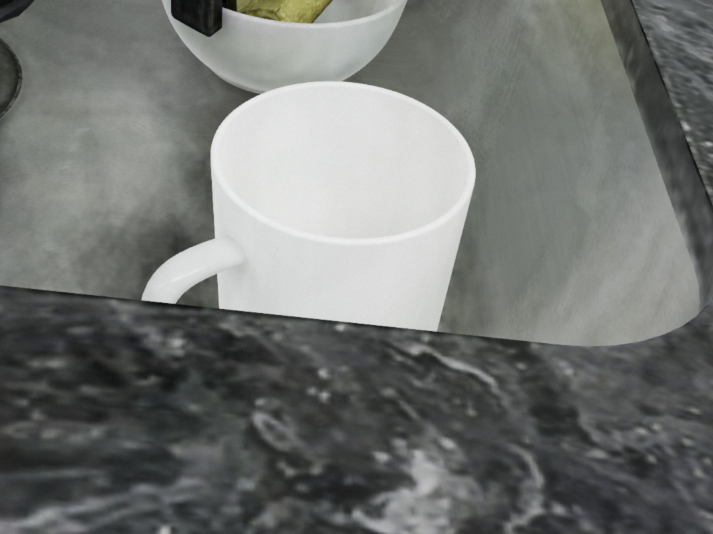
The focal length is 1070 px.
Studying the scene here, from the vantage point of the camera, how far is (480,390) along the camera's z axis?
0.186 metres

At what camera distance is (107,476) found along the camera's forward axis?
6.33 inches

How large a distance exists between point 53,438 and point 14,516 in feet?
0.048

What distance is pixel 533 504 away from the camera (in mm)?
170

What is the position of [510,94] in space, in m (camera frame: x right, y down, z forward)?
(0.060, -0.068, 0.420)

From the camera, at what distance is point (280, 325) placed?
0.621 feet

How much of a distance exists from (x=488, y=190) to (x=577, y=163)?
9.2cm

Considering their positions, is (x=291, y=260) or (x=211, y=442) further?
(x=291, y=260)

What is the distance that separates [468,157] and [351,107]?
0.049 metres

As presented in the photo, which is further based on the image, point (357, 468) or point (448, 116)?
point (448, 116)

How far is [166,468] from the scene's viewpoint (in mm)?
164

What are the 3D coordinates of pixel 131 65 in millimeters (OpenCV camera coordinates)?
(-105, -94, 500)

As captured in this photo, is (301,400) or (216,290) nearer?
(301,400)

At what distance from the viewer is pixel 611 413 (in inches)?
7.35

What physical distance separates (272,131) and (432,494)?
7.86 inches

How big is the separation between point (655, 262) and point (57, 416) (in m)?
0.160

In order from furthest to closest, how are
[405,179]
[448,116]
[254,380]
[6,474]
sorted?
[448,116], [405,179], [254,380], [6,474]

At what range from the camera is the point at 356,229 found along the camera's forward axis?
38.2 centimetres

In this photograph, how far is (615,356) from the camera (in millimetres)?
197

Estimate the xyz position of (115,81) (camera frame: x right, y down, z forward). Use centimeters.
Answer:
(-11.0, -8.5, 48.9)

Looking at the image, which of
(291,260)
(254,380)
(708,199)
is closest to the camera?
(254,380)

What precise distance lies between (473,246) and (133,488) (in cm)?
27.4

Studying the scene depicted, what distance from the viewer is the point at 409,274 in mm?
305
